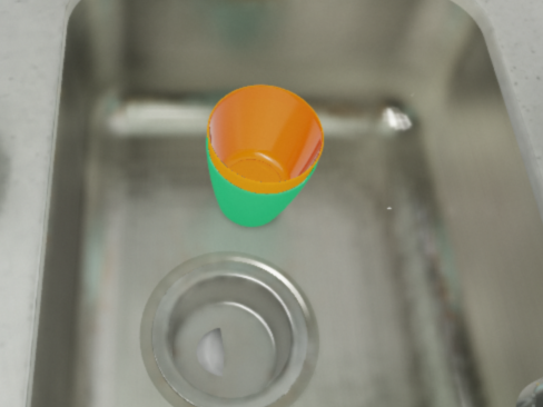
the orange cup at (269, 118) depth from viewpoint: 49.3 cm
point (323, 155) or the green cup at (240, 199) farther away: point (323, 155)
distant one of point (80, 28), point (283, 231): point (283, 231)
Euclidean the orange cup at (269, 118)–the green cup at (240, 199): 7.0 cm
